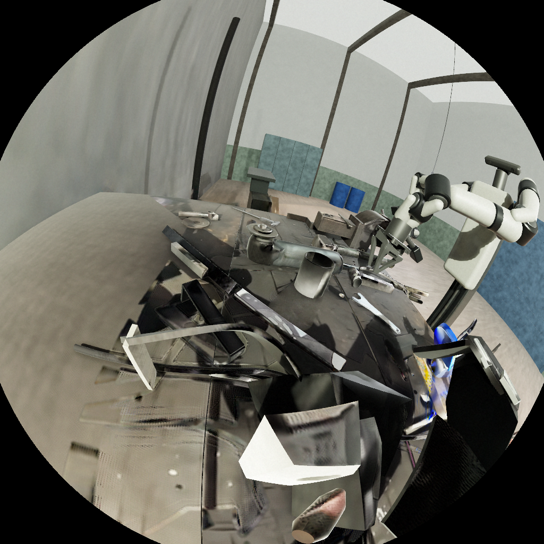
For this photo, is the tall black pole at pixel <198, 169> or the long flat steel bar at pixel <259, 308> closer to the camera? Answer: The long flat steel bar.
Estimate the distance from the camera to the point at <192, 346>. Answer: Approx. 0.248 meters.
between the point at <319, 281> and the point at <96, 190> which is further from camera Answer: The point at <96, 190>.
how far away is the point at <143, 340> from the camera in this shot Answer: Approx. 0.135 meters.
The point at <159, 262> is how far from the camera? Answer: Approx. 0.383 meters.
